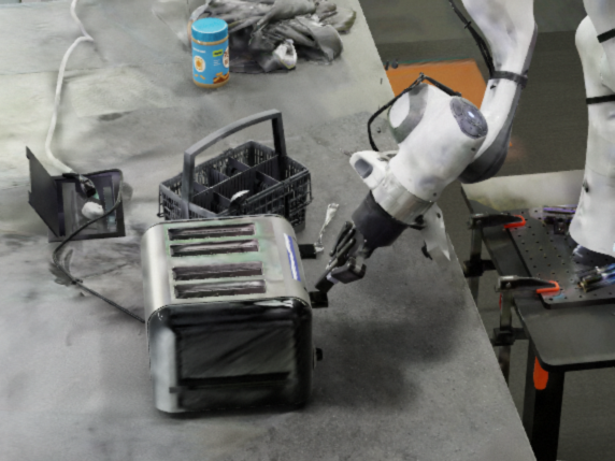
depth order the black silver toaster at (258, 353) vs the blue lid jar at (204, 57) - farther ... the blue lid jar
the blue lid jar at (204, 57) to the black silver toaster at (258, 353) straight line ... 106 centimetres
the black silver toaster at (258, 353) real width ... 27 centimetres
